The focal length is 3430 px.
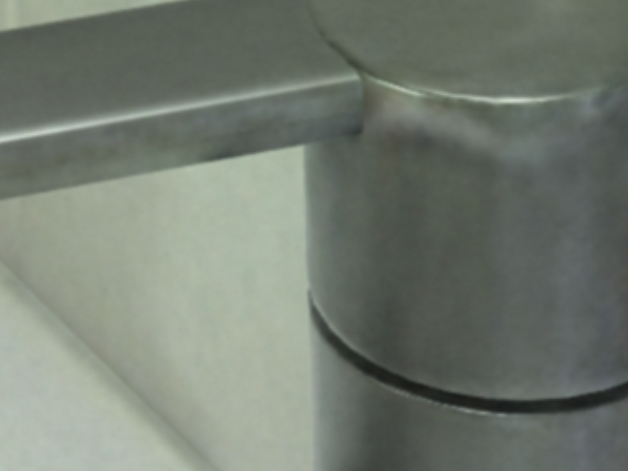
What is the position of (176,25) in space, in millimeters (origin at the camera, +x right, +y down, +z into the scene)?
(-13, -20, 333)

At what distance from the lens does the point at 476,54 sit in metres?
0.326

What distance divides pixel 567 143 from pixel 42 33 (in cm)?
5.2

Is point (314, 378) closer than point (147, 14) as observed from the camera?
No

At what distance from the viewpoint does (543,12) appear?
33.2 centimetres

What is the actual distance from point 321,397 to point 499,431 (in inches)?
0.90

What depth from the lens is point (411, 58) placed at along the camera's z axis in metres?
0.326

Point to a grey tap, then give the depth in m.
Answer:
[481, 67], 0.324 m

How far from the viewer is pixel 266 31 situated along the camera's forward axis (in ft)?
1.087

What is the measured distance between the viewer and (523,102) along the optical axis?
1.049 ft

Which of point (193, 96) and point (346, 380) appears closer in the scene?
point (193, 96)

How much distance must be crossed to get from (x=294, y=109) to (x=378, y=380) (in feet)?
0.114

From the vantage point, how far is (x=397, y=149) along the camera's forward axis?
1.071ft

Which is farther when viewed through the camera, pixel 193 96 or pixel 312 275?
pixel 312 275

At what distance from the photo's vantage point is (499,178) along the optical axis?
1.064 feet

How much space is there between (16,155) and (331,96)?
0.030m

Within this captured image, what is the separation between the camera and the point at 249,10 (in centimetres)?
33.5

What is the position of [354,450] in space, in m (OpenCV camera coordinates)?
(0.004, 0.022, 0.354)
